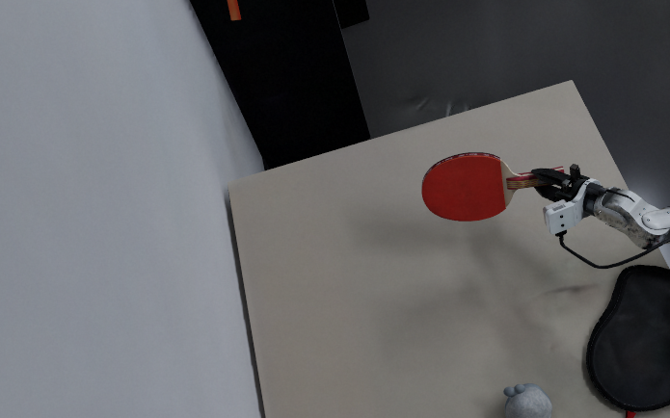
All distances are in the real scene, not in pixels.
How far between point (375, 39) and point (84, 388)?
8.188ft

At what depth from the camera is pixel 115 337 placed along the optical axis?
0.96m

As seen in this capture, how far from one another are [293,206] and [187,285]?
0.52m

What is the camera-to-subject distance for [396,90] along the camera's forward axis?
9.861 ft

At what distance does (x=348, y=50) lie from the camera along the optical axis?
10.375 feet

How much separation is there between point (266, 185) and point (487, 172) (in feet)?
1.82

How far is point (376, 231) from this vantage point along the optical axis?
1761mm

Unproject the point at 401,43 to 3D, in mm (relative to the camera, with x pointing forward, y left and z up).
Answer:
(3125, -242, 602)

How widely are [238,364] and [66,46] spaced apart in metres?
0.69

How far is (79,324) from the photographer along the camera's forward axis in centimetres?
86.9

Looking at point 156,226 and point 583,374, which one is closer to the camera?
point 156,226

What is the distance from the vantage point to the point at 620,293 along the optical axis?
1.56 m

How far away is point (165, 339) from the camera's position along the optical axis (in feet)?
3.76

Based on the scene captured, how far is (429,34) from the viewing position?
10.245 feet

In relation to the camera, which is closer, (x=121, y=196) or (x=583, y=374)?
(x=121, y=196)

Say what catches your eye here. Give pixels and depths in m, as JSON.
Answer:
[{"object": "red table tennis paddle", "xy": [469, 192], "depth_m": 1.562}]

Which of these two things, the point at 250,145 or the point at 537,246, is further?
the point at 250,145

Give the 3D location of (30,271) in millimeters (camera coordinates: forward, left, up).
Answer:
(791, 281, -57)
